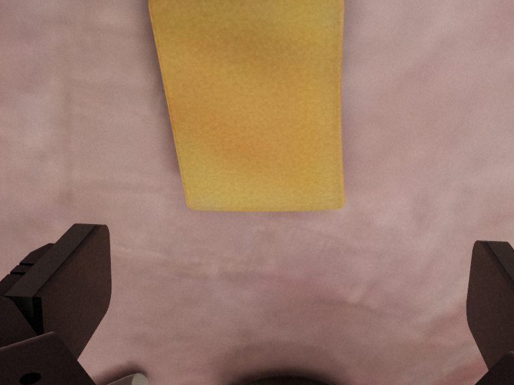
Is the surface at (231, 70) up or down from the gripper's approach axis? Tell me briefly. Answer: You'd move up.
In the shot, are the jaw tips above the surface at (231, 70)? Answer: No.
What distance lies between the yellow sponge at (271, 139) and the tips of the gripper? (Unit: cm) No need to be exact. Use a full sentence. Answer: Measured from the fingertips, the yellow sponge is 10 centimetres away.
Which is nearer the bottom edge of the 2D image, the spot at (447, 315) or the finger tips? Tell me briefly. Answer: The spot at (447, 315) is closer to the bottom edge than the finger tips.
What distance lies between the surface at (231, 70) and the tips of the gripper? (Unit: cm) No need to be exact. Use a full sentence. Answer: Measured from the fingertips, the surface at (231, 70) is 10 centimetres away.
